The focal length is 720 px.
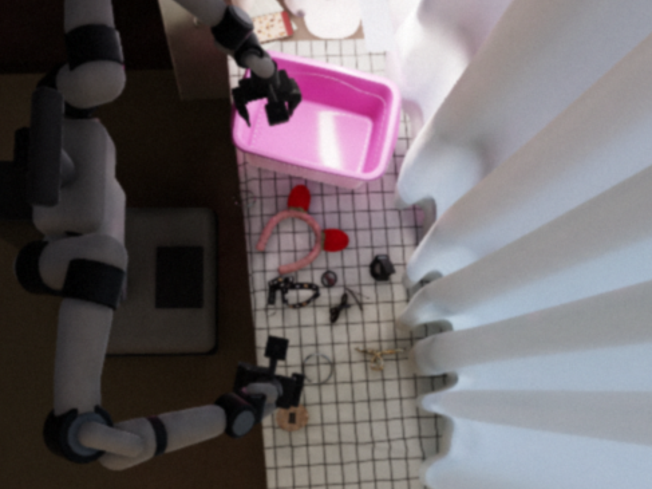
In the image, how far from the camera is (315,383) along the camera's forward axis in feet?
5.672

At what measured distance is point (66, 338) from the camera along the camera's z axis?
3.457 feet

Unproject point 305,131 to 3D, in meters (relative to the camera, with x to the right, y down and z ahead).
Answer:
(-0.052, -0.288, 1.853)

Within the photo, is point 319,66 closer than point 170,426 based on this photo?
No

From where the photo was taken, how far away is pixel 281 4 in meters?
1.922

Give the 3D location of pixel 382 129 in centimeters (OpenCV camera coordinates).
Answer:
(13.4, -27.6, 174.1)

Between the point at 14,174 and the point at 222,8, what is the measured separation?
48.0 cm

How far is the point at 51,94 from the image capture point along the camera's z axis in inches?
41.40

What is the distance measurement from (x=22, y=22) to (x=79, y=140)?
125.3 centimetres

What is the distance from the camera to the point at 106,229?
1219mm

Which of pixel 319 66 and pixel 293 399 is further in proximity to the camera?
pixel 319 66

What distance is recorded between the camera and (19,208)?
1254mm

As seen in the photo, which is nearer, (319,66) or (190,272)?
(319,66)

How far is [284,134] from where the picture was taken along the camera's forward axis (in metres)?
1.847

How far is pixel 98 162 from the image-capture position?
1.184 meters

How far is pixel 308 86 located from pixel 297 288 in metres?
0.501

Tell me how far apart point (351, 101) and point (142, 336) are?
1.003 m

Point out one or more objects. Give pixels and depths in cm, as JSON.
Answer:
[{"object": "pink headband", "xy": [342, 241], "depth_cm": 177.2}]
